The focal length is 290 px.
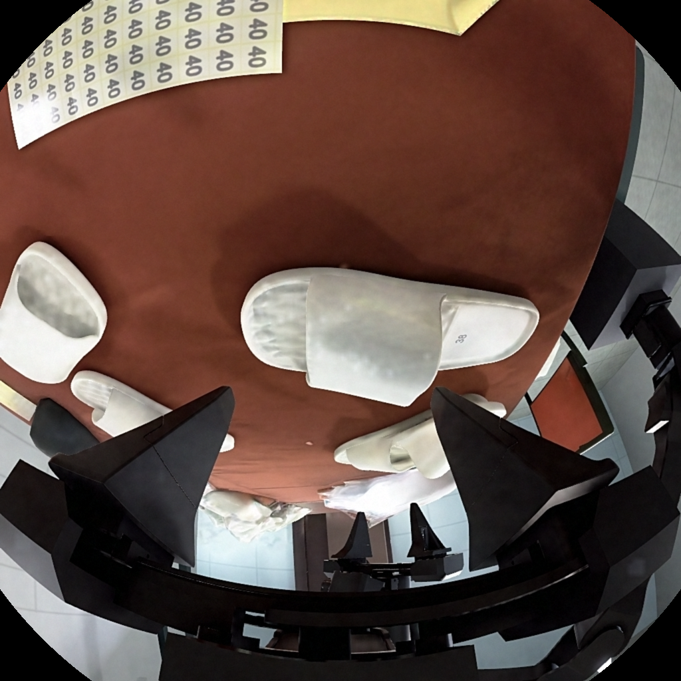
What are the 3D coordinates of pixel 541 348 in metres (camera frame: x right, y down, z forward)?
(0.216, 0.009, 0.262)

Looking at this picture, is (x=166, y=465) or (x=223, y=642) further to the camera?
(x=166, y=465)

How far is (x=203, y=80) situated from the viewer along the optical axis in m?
0.078

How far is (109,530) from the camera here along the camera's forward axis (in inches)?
1.82

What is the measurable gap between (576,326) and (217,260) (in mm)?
423

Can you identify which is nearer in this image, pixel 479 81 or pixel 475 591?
pixel 475 591

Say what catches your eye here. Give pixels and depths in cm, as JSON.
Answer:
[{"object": "white slipper", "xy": [367, 332], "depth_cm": 14.5}]

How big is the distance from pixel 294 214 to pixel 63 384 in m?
0.373

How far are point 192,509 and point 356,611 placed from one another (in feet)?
0.215

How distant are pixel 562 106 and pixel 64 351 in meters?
0.367

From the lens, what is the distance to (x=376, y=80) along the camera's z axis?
0.293 feet

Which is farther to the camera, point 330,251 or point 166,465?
point 330,251

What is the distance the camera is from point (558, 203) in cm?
13.5

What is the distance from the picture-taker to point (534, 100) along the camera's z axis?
3.45 inches

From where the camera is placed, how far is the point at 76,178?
0.314 ft

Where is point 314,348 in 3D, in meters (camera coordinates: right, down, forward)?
(-0.014, 0.004, 0.157)

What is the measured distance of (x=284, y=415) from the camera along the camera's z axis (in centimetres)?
32.4

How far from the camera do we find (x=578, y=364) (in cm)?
68.7
